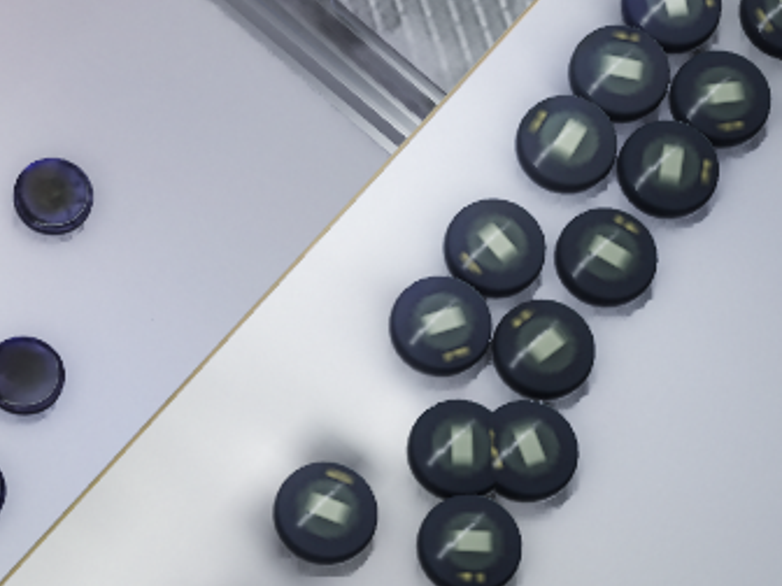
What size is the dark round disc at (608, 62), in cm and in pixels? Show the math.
Real size ≈ 3.1 cm
Opposite edges: (579, 42), (660, 99)
Size in the image = √((660 - 579)² + (99 - 42)²) = 99 px
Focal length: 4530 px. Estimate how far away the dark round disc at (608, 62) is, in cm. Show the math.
Depth = focal length · real size / size in the image = 4530 · 3.1 / 99 = 141.8 cm
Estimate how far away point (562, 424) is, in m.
1.370
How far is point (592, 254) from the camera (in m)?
1.390
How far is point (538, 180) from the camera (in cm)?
140.3
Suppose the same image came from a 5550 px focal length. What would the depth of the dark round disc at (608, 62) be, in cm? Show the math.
Depth = focal length · real size / size in the image = 5550 · 3.1 / 99 = 173.8 cm
